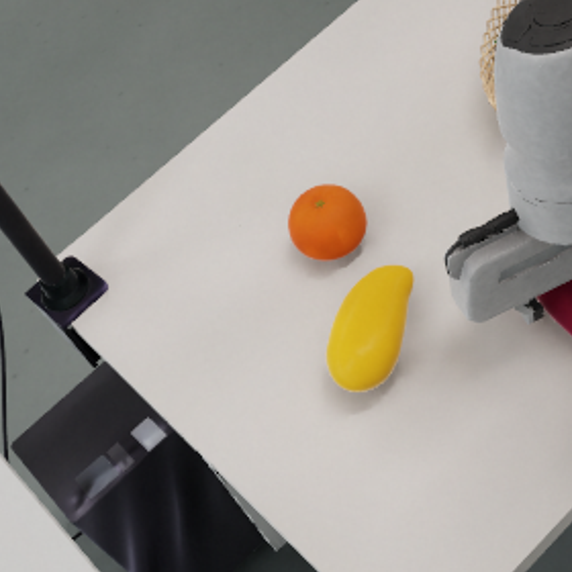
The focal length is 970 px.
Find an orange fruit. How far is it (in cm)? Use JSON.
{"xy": [325, 213], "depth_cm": 91.1}
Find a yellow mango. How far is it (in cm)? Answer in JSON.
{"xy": [366, 334], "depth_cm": 82.2}
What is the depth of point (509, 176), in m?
0.687
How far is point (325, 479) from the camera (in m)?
0.824
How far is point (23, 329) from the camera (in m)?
2.078
